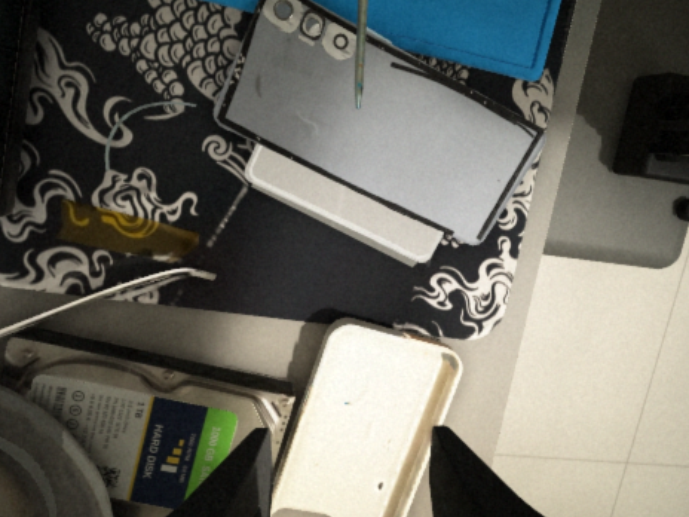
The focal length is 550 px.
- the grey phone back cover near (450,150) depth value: 28.7 cm.
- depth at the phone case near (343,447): 32.8 cm.
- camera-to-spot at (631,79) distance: 89.2 cm.
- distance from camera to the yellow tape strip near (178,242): 29.3 cm.
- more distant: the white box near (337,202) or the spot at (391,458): The spot at (391,458).
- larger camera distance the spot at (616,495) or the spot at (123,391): The spot at (616,495).
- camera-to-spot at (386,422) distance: 32.7 cm.
